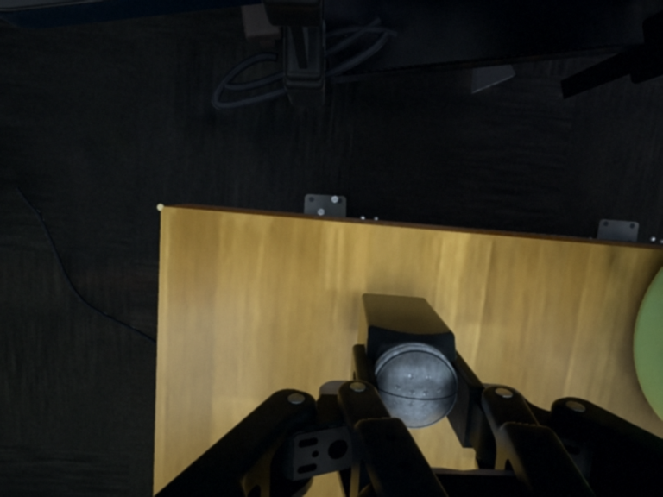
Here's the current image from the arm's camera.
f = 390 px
Comparing the black bottle near (395, 352) and the cords near (260, 99), the more distant object is the cords.
The distance from the camera to the surface at (281, 210) is 36.6 inches.
The estimated depth of the surface at (431, 127) from the camera is 35.8 inches.
By my estimate, the surface at (479, 435) is 4.8 inches from the camera.
In camera coordinates, the surface at (53, 303) has a depth of 37.5 inches.
In the real scene, the black bottle near (395, 352) and the cords near (260, 99) are separated by 7.8 inches, point to point.
